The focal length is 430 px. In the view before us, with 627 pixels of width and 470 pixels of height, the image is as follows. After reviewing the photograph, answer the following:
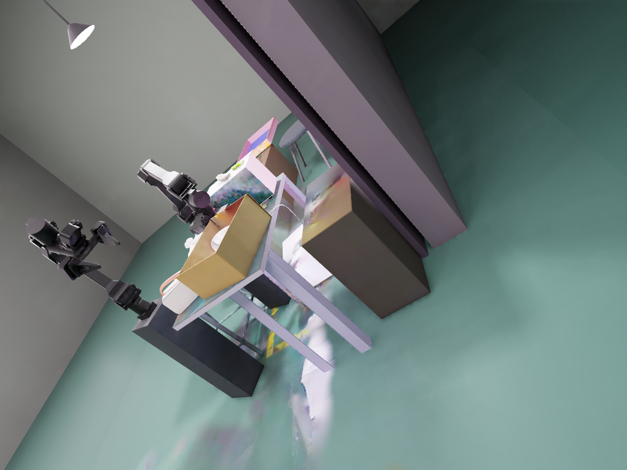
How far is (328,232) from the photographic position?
131.1cm

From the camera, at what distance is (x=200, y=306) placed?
1.302 meters

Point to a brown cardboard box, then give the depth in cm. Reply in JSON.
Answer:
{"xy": [201, 272], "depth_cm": 122.8}

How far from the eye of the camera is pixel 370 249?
4.405 feet

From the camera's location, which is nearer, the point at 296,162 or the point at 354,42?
the point at 354,42

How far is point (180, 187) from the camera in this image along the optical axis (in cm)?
144.8

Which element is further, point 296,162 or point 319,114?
point 296,162

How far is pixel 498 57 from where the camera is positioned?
2.222m

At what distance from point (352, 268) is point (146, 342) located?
2.280m

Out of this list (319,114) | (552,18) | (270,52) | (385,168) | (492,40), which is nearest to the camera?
(270,52)

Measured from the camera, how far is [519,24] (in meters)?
2.303

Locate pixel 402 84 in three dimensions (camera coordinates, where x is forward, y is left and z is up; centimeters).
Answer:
(287.0, -59.3, 100.5)

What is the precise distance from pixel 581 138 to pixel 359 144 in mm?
747

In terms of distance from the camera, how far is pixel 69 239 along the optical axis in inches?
46.84

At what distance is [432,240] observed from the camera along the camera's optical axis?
1.556 m

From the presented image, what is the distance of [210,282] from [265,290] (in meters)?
0.781

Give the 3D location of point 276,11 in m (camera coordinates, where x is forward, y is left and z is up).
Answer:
(1.155, 0.099, 0.599)

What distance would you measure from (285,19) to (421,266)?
0.902 m
